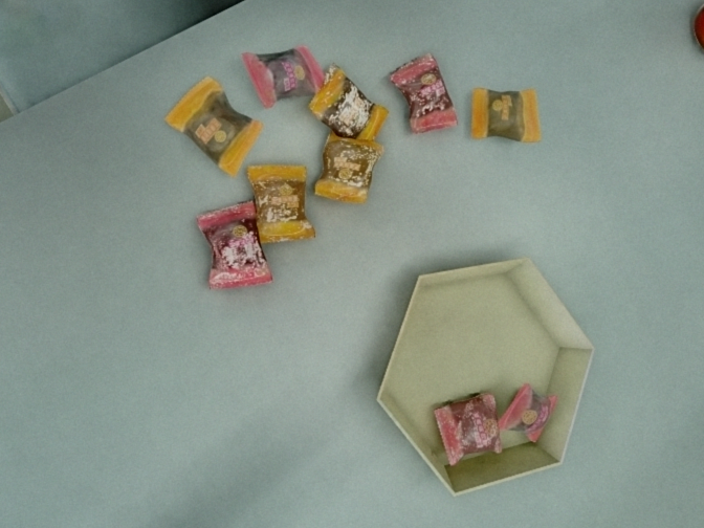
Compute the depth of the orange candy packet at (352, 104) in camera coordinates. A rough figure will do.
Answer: 0.41 metres
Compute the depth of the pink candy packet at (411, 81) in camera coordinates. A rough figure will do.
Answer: 0.43 metres
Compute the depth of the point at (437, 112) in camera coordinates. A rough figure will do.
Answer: 0.44 metres
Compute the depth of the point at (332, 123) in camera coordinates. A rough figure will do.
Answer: 0.41 metres
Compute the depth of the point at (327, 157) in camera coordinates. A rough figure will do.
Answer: 0.42 metres
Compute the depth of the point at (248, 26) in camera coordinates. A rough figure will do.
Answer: 0.41 metres
